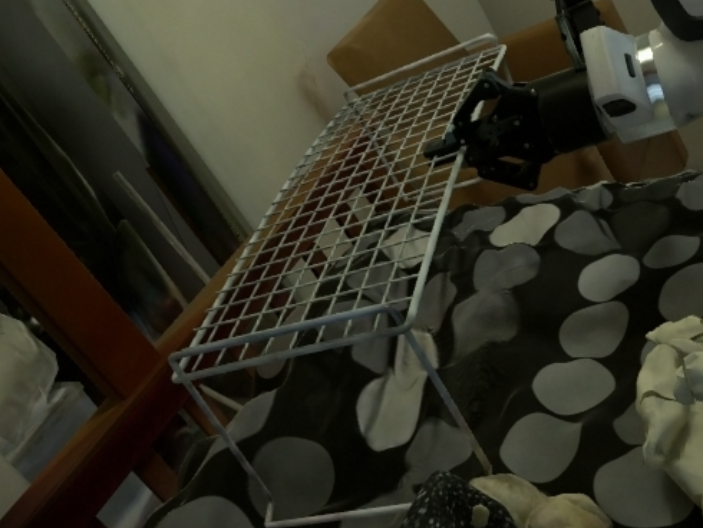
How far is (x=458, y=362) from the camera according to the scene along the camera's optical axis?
0.86 m

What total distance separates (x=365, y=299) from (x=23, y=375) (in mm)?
1172

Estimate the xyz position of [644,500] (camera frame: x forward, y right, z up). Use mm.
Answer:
(602, 220, -177)

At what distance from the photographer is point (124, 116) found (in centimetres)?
197.7

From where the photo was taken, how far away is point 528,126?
728mm

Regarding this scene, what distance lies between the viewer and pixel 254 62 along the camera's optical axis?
7.203 ft

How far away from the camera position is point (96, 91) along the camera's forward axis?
196.2 cm

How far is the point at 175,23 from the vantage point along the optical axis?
6.613ft

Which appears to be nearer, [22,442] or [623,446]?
[623,446]

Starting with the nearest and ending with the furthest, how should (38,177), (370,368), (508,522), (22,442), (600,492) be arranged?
(508,522)
(600,492)
(370,368)
(22,442)
(38,177)

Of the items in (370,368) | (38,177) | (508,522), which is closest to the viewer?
(508,522)

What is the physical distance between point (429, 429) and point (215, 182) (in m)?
1.36

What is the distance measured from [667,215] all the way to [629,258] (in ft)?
0.24

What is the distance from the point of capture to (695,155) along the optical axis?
2.44 meters

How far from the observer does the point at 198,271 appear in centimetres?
227.0

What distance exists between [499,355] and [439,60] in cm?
153.4

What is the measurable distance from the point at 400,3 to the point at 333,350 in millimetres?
1532

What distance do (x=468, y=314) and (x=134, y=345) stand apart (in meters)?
0.40

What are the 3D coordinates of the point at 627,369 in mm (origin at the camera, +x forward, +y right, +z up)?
(758, 264, -100)

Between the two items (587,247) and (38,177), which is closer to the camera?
(587,247)

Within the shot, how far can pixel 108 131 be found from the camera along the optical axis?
2.50 metres

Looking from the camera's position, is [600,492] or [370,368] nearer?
[600,492]

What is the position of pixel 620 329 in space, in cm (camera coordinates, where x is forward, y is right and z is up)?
(79.8, 27.1, -6.5)
